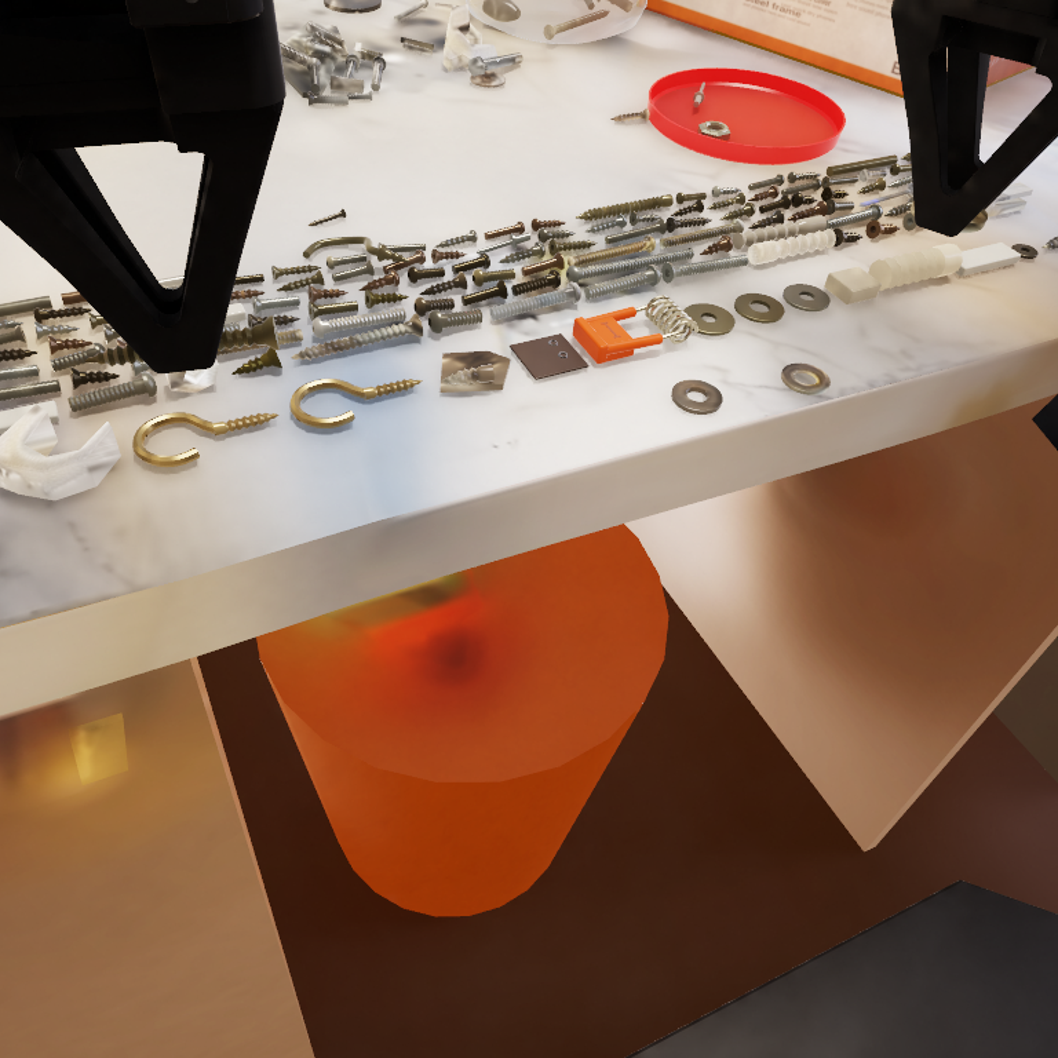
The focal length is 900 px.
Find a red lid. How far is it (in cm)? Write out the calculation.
Position in the image: (790, 116)
Endpoints: (647, 102), (842, 130)
Span in the image = √((842 − 647)² + (130 − 102)²) = 197 px
Actual span ≈ 10.5 cm
Depth = focal length × actual span / span in the image = 900 × 10.5 / 197 = 48.0 cm
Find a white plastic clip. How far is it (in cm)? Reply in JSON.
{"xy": [57, 480], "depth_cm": 26.9}
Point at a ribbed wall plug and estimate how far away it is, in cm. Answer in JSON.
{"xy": [907, 265], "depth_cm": 37.3}
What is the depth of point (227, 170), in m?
0.18
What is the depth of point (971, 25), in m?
0.27
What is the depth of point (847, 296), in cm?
36.8
